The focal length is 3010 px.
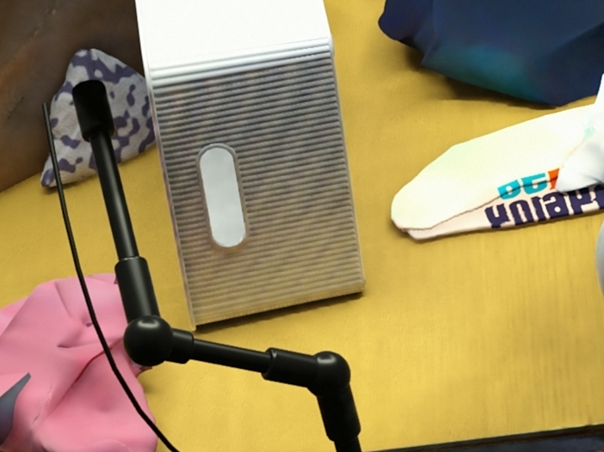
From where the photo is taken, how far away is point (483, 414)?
8.400 ft

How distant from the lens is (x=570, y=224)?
2.77m

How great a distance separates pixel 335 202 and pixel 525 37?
36.9cm

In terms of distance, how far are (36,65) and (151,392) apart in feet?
1.41

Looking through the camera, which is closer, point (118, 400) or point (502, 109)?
point (118, 400)

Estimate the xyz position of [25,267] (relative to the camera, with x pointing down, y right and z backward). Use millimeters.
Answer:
(40, -262, -2859)

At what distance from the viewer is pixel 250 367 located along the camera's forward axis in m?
2.19

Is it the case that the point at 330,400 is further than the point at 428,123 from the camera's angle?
No

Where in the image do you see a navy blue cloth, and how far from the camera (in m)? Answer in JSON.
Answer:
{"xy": [518, 41], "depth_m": 2.936}

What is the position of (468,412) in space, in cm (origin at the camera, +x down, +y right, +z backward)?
(15.9, 14.2, -256.6)

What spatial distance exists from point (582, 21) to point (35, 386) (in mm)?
706

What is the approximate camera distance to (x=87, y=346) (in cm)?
259.6

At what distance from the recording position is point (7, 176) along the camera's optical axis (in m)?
2.97

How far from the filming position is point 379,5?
124.51 inches

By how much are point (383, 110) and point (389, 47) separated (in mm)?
120

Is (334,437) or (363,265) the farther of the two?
(363,265)

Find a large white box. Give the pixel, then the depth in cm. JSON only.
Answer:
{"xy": [284, 229], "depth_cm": 267.3}

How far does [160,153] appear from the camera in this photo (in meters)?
2.60

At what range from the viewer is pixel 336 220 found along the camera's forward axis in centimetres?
267.9
